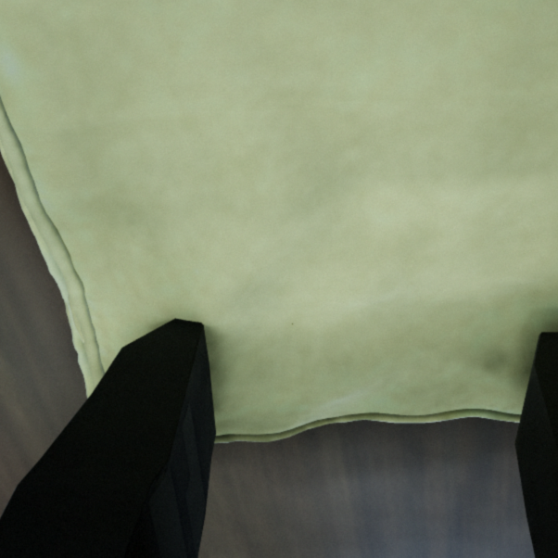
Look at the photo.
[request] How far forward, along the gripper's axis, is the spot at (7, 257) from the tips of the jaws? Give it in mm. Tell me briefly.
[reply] Roughly 6 mm.
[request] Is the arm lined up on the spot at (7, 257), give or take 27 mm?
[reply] No.
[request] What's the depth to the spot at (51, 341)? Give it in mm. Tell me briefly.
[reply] I'd say 137 mm.
